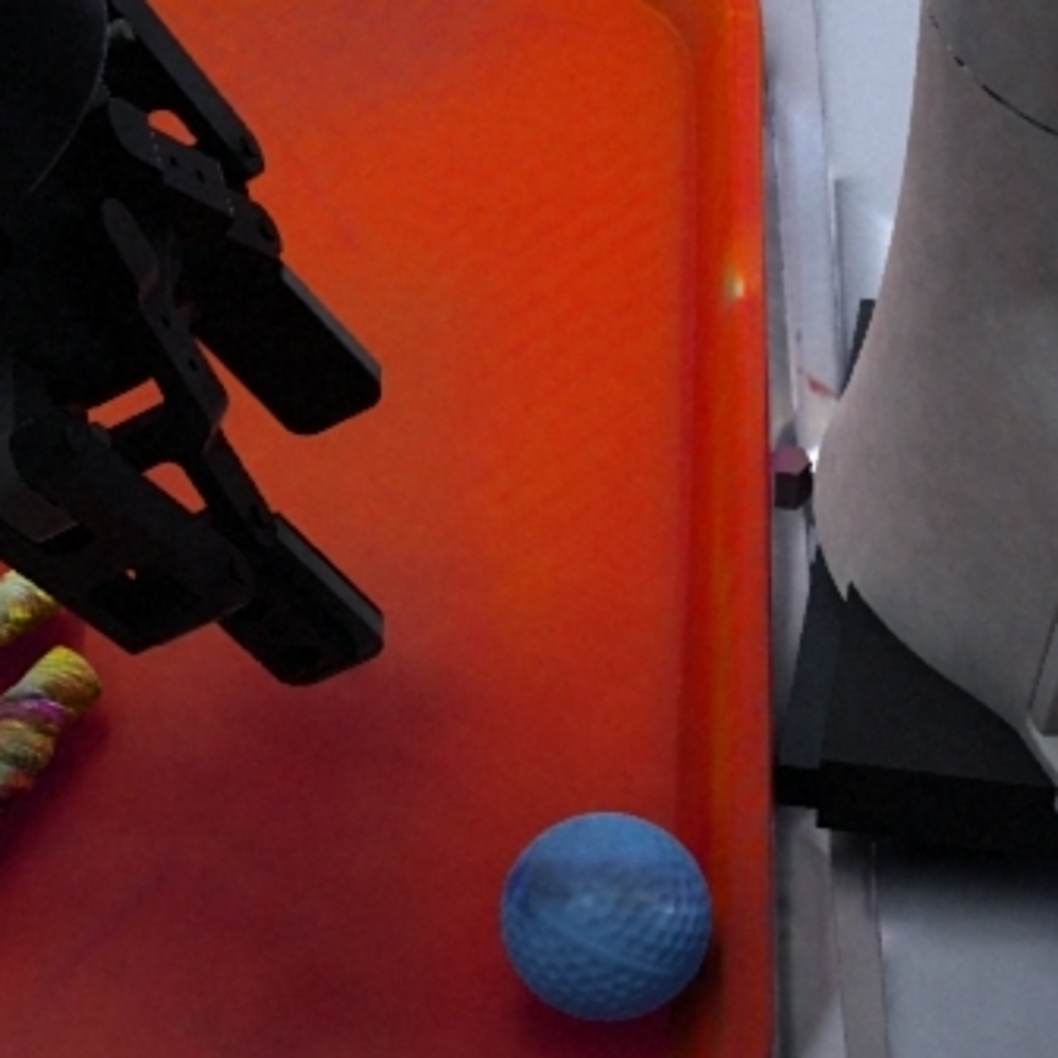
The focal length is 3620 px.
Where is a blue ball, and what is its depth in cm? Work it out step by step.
Location: (587, 889)
Opposite edges: (500, 916), (711, 916)
Size in the image = 711 - 500 = 211 px
Actual size: about 4.0 cm
Depth = focal length * actual size / size in the image = 3620 * 4.0 / 211 = 68.6 cm
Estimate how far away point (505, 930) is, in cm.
70.1
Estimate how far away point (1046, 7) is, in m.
0.617
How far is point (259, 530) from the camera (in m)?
0.643
